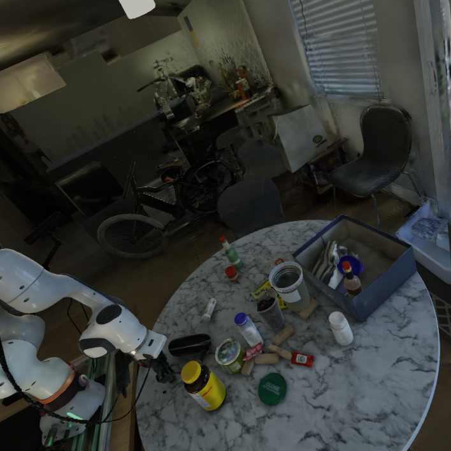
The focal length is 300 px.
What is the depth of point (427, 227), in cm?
195.0
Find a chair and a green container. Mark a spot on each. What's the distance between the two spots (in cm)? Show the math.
Chair: at (362, 181), depth ≈ 204.5 cm
Green container: at (233, 367), depth ≈ 93.7 cm
Gap in the image plane ≈ 102.3 cm
Depth gap = 204.5 − 93.7 = 110.8 cm
Total distance = √(gap in the image plane² + depth gap²) = √(102.3² + 110.8²) = 150.8 cm
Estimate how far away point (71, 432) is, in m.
0.992
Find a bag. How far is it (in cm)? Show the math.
Position in the image: (286, 125)
Edges: (278, 112), (313, 157)
Apparent span = √((313 − 278)² + (157 − 112)²) = 57 px
Actual span ≈ 46.9 cm
Distance = focal length × actual span ÷ apparent span = 300 × 46.9 ÷ 57 = 246.8 cm
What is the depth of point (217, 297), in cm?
126.0
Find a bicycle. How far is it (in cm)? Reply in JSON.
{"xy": [128, 181], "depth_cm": 259.5}
